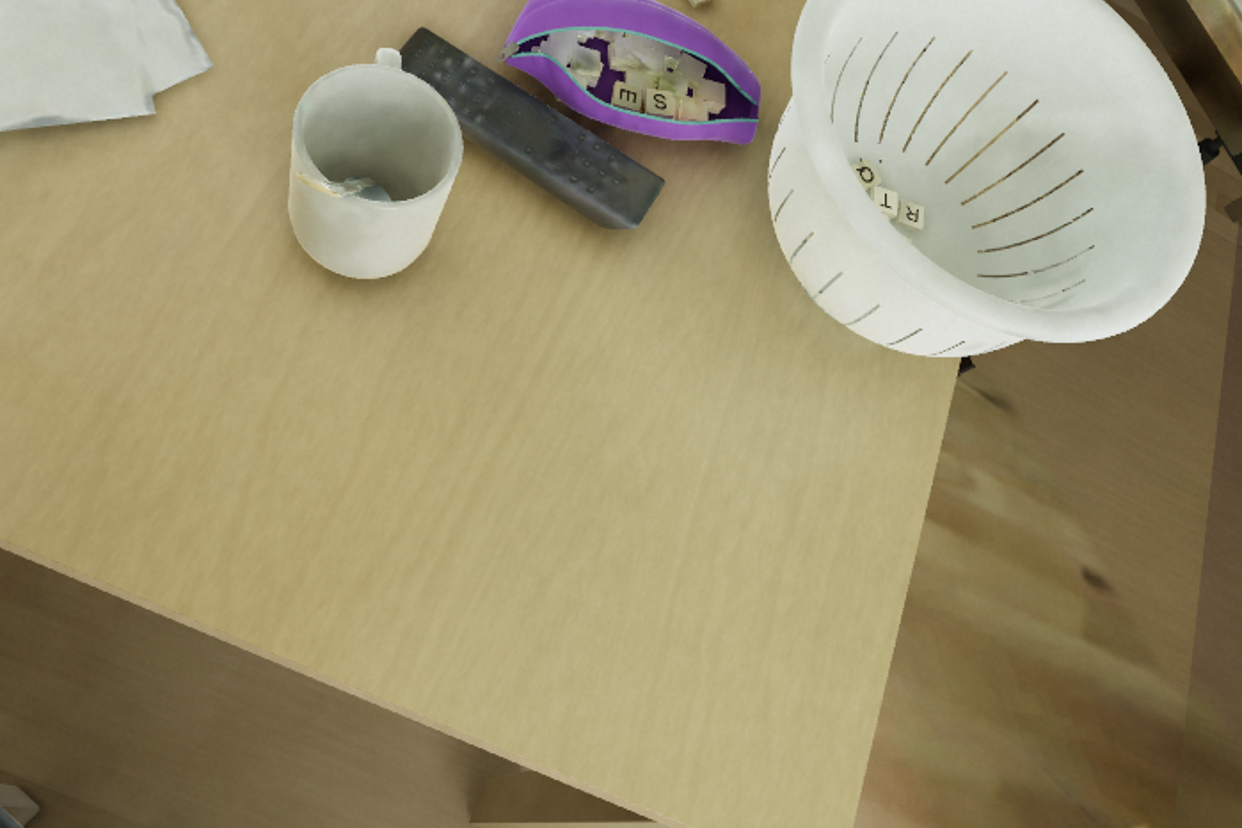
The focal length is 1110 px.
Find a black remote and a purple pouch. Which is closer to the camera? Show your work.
Black remote: pixel (487, 119), depth ~ 67.2 cm
Purple pouch: pixel (594, 45), depth ~ 74.4 cm
Comparison: 67.2 < 74.4
Answer: black remote
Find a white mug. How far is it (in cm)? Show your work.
Position in the image: (402, 109)
Endpoints: (325, 267), (404, 71)
Size in pixels = sqrt((404 - 325)**2 + (267 - 71)**2) = 211 px
Physical size ~ 11.4 cm
Depth = focal length * physical size / size in pixels = 1110 * 11.4 / 211 = 60.0 cm
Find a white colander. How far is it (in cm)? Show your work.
Position in the image: (1120, 116)
Endpoints: (773, 143), (1197, 143)
Size in pixels = 1197 - 773 = 424 px
Physical size ~ 25.2 cm
Depth = focal length * physical size / size in pixels = 1110 * 25.2 / 424 = 66.0 cm
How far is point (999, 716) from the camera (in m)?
1.551
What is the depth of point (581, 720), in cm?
58.9
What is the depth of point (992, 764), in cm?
152.2
